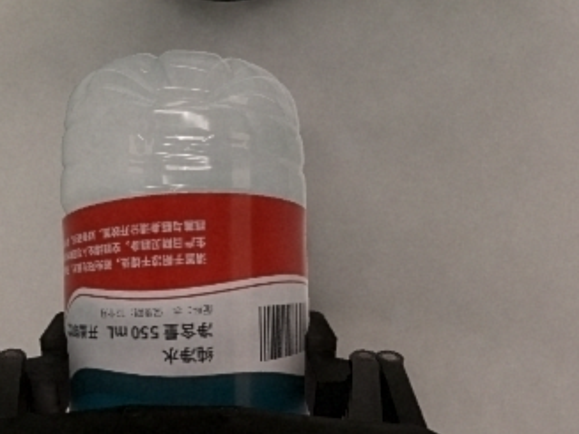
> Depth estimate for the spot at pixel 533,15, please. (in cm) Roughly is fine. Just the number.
16
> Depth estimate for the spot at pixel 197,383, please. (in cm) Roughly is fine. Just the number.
10
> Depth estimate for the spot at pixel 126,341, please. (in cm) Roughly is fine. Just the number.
10
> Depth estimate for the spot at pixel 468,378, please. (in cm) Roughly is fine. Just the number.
16
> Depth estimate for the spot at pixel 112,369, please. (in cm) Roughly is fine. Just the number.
10
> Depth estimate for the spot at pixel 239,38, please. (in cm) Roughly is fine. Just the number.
20
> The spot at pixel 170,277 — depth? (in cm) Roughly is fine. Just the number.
10
